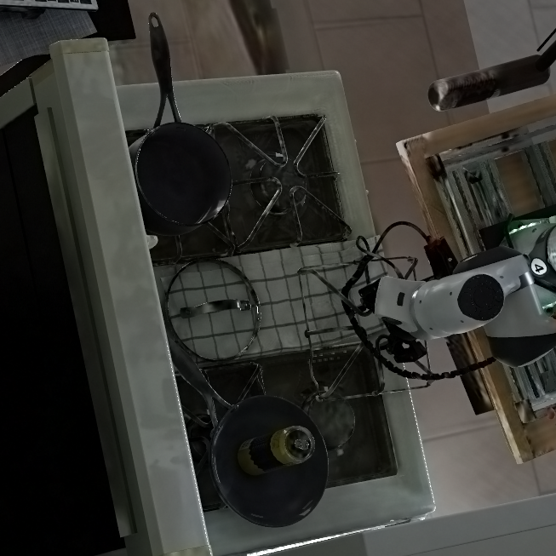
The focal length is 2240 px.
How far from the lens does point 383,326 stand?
12.066 ft

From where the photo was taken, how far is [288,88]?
369.3cm

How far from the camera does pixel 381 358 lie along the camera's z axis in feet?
11.616

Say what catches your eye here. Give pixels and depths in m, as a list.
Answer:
- glass pot lid (220,318): 3.527 m
- grate (382,382): 3.578 m
- dark saucepan (173,180): 3.517 m

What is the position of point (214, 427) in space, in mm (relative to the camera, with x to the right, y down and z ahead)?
(-97, 227, 3419)

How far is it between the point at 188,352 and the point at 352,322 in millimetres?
269

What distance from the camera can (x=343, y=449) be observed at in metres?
3.627

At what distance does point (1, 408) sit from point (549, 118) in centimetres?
120.3

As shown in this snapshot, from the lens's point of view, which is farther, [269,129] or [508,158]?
[508,158]

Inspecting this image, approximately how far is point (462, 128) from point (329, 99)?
0.439 m

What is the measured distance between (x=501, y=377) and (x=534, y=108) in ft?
1.737

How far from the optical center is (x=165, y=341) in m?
3.183

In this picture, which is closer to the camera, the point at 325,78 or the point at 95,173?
the point at 95,173

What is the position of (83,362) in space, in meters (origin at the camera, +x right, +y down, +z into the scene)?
(-0.290, 0.125, 3.331)

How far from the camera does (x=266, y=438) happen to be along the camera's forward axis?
3.396 m

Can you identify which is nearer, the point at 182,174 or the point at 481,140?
the point at 182,174

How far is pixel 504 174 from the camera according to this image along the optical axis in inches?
162.00

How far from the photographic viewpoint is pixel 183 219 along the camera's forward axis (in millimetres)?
3510
